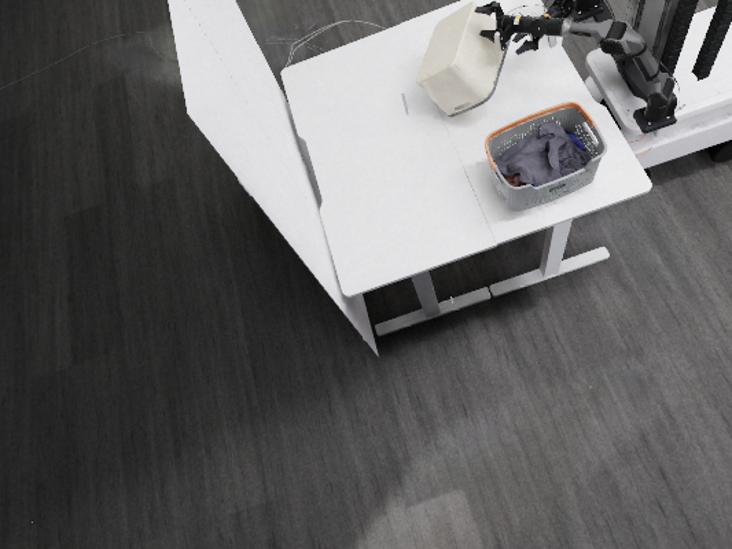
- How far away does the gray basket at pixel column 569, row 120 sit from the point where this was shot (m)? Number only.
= 2.04
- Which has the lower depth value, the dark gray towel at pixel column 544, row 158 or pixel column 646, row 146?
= dark gray towel at pixel column 544, row 158
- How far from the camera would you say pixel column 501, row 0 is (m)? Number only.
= 2.47
